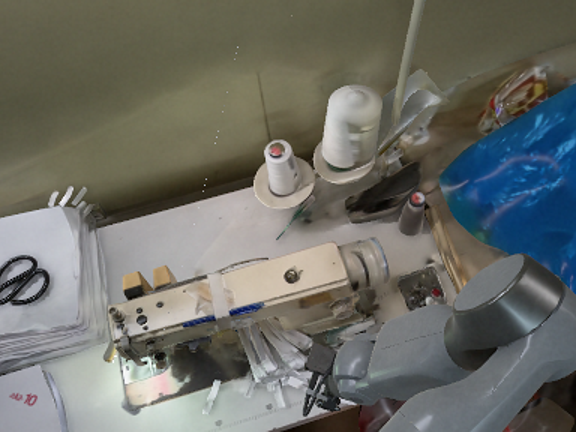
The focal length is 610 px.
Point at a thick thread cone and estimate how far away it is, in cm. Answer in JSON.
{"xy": [347, 144], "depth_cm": 120.5}
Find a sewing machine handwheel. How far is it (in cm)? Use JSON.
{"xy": [377, 254], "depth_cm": 112.1}
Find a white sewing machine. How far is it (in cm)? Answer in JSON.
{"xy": [161, 377], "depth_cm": 122.5}
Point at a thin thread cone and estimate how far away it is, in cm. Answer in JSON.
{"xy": [278, 165], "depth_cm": 119.7}
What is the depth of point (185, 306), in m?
1.067
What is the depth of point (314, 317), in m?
1.183
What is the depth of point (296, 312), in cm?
113.4
